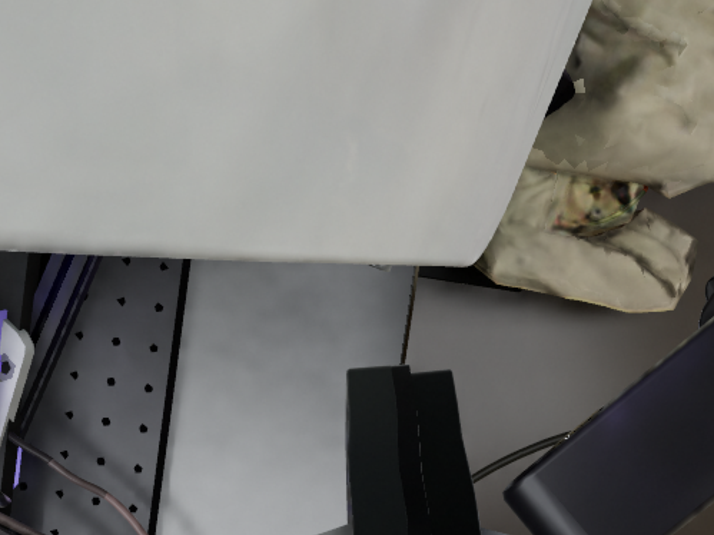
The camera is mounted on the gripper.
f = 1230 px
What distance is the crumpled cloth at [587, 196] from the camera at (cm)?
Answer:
Depth: 151.9 cm.
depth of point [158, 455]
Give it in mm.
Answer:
762 mm or so.
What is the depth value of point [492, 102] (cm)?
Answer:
24.6 cm or so.
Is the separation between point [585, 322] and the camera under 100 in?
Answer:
yep
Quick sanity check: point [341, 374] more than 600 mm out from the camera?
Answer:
yep
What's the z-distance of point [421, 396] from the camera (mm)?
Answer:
About 121 mm from the camera.
